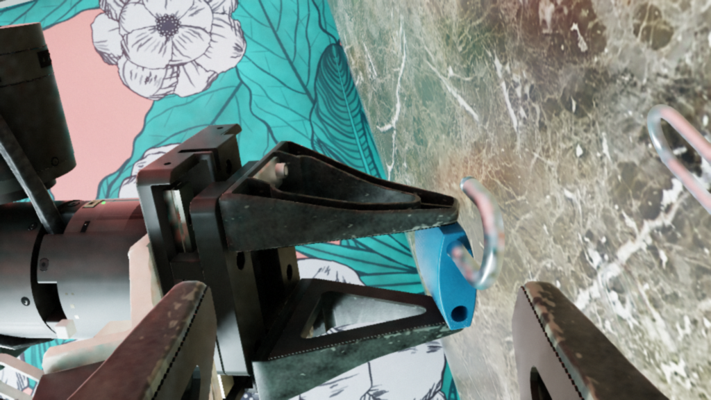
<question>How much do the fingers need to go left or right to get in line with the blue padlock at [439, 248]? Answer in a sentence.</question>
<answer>The side-to-side move that centers the gripper on the blue padlock at [439, 248] is 27 mm right.</answer>
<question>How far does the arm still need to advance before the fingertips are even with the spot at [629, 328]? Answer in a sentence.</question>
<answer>The axial distance from the jaws to the spot at [629, 328] is 110 mm.</answer>
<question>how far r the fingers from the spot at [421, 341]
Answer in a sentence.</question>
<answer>The gap between the jaw tips and the spot at [421, 341] is about 132 mm.</answer>
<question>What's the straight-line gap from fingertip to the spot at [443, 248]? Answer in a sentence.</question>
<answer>Measured from the fingertips, the spot at [443, 248] is 111 mm away.</answer>
